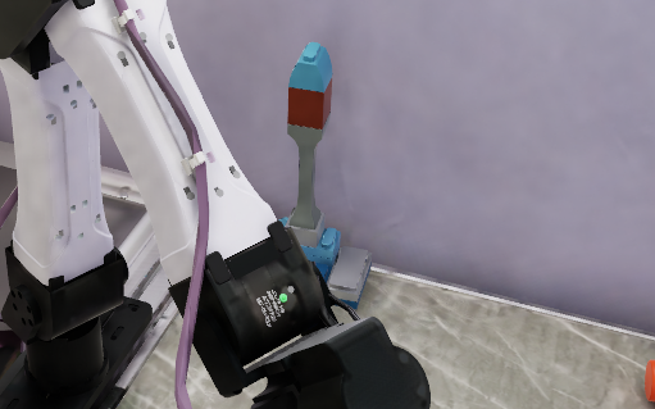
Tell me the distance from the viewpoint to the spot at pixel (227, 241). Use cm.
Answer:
75.2 cm
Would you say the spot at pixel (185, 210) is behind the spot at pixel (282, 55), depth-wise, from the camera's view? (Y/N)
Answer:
N
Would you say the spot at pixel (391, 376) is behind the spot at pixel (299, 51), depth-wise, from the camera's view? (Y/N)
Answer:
N
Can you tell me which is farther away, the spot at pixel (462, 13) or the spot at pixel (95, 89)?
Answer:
the spot at pixel (462, 13)
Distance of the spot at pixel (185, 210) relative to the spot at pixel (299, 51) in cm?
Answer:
45.0 cm
